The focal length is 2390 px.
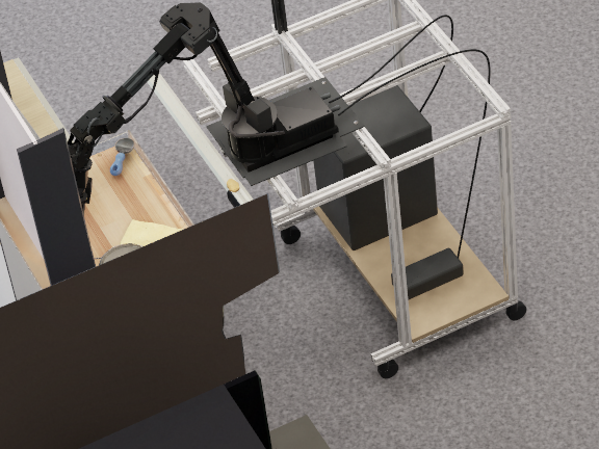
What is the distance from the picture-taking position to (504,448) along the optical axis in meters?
4.706

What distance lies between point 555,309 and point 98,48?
1359mm

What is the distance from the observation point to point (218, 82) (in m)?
5.521

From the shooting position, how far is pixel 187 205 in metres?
5.254

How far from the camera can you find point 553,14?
5578 mm

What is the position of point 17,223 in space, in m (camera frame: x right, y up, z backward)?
(-0.522, 0.001, -4.414)

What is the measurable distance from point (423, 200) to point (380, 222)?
10.5cm

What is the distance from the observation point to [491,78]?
5.446 m

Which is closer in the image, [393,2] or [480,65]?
[393,2]

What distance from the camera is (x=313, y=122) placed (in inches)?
174.50

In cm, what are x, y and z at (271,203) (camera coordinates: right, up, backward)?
(-6.0, 4.7, -523.5)

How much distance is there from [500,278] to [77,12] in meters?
1.348

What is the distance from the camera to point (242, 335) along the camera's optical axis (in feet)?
16.324

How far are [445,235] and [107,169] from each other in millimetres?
846

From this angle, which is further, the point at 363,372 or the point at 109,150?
the point at 363,372

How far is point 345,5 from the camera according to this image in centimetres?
478.0

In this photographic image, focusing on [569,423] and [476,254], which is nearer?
[569,423]
